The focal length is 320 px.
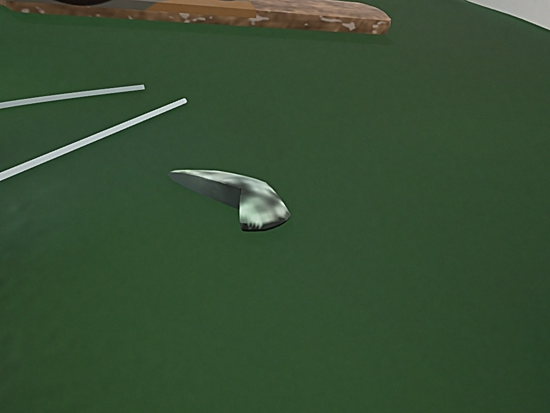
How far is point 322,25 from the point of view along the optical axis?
0.481 m

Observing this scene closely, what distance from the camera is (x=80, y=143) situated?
222 mm

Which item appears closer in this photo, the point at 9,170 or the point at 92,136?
the point at 9,170

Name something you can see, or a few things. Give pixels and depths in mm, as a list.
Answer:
- white rod (18, 170): 196 mm
- grey white wedge (221, 187): 203 mm

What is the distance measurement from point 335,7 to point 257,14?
0.148 metres

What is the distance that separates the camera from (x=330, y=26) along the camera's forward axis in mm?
486

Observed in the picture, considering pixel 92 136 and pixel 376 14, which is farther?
pixel 376 14

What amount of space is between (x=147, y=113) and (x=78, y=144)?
6.0 cm

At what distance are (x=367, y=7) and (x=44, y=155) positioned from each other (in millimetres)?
552

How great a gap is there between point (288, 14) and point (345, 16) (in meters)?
0.094

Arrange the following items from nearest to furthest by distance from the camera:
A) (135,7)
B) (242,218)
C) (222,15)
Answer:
(242,218), (135,7), (222,15)

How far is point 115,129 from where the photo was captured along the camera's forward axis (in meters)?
0.240

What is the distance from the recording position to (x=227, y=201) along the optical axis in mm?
206

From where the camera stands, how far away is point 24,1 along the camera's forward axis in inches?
14.17

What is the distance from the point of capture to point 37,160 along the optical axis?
0.668 ft

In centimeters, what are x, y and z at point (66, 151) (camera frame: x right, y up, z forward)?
(-14.0, 3.7, 21.6)

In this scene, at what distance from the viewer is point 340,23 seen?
1.597 ft

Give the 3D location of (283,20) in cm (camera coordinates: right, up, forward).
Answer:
(1.3, 26.5, 45.8)
